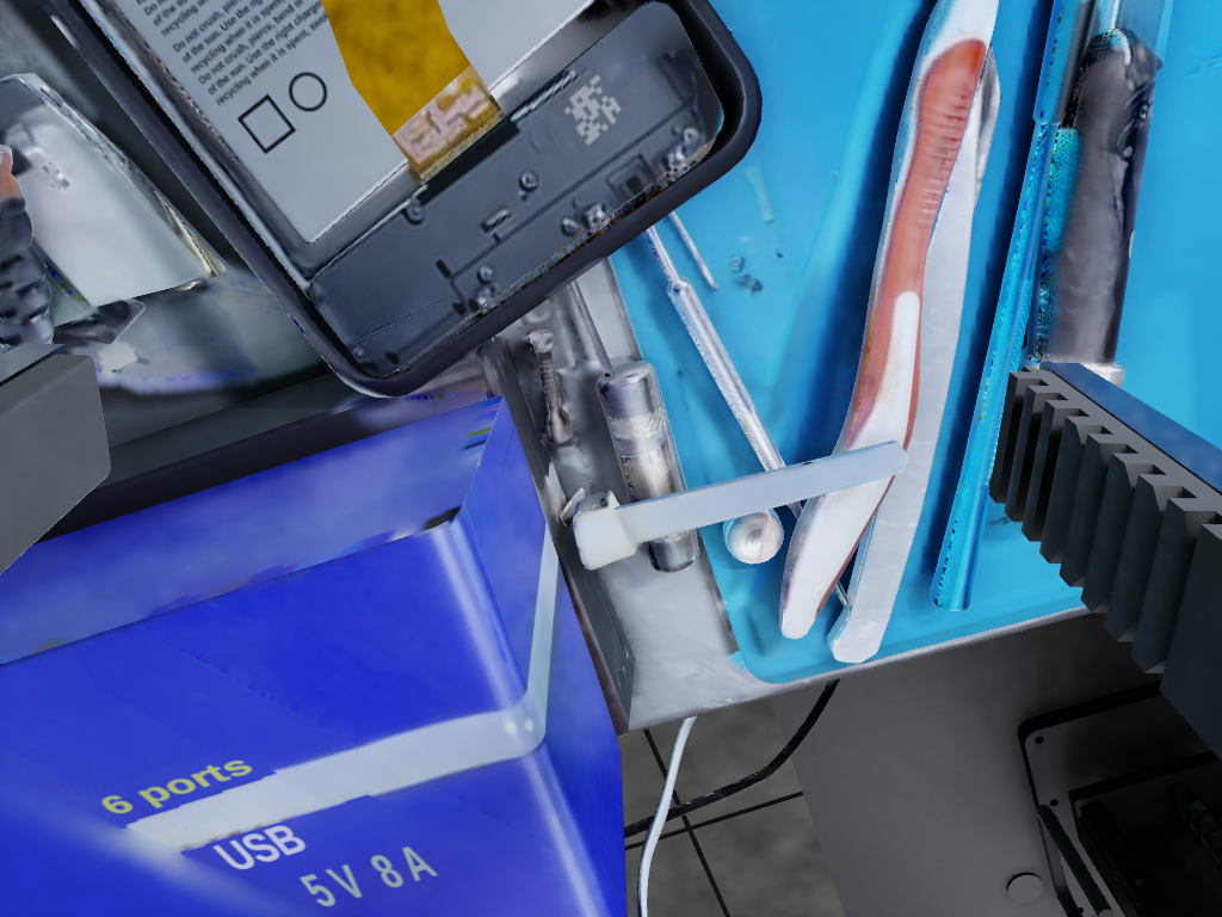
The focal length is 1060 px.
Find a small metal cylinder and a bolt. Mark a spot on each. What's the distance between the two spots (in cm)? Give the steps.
Small metal cylinder: pixel (640, 410), depth ≈ 20.6 cm
Bolt: pixel (554, 426), depth ≈ 21.3 cm
Gap in the image plane ≈ 1.7 cm
Depth gap = 21.3 − 20.6 = 0.7 cm
Distance = √(gap in the image plane² + depth gap²) = √(1.7² + 0.7²) = 1.8 cm
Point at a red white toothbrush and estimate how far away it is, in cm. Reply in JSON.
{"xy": [907, 246], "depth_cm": 19.2}
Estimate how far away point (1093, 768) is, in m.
0.785
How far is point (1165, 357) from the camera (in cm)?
21.6
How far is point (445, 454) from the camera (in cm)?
16.5
